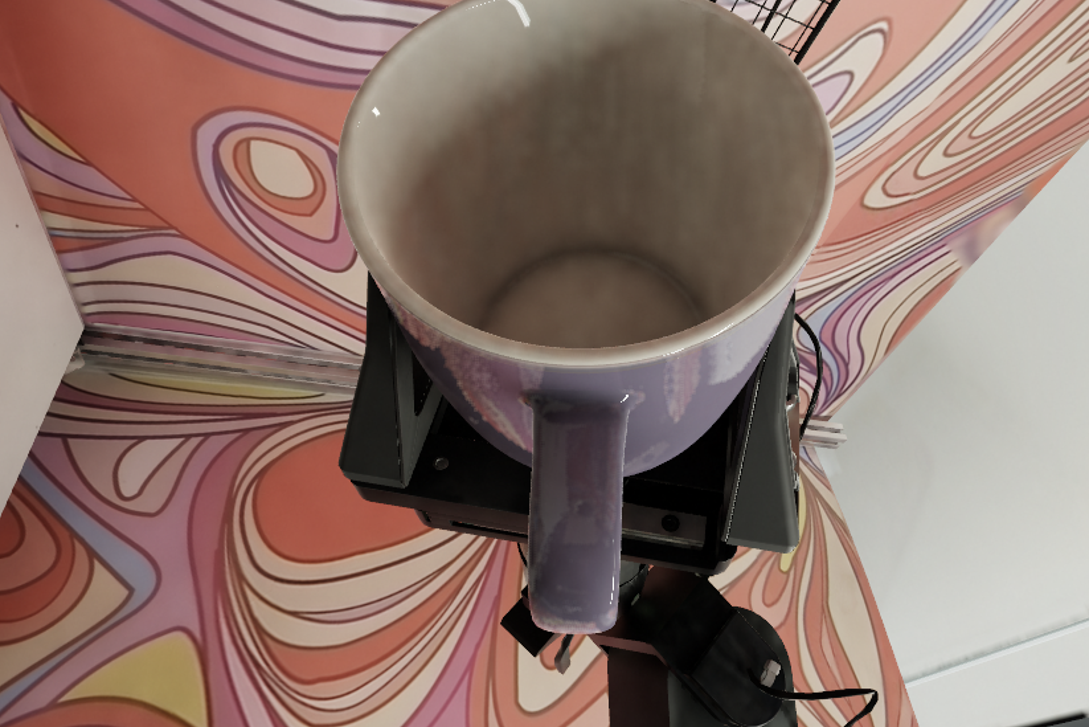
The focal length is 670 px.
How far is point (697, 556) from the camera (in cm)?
20.6
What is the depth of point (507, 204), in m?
0.179
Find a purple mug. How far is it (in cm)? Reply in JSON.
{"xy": [514, 155], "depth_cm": 16.7}
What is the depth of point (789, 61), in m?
0.124
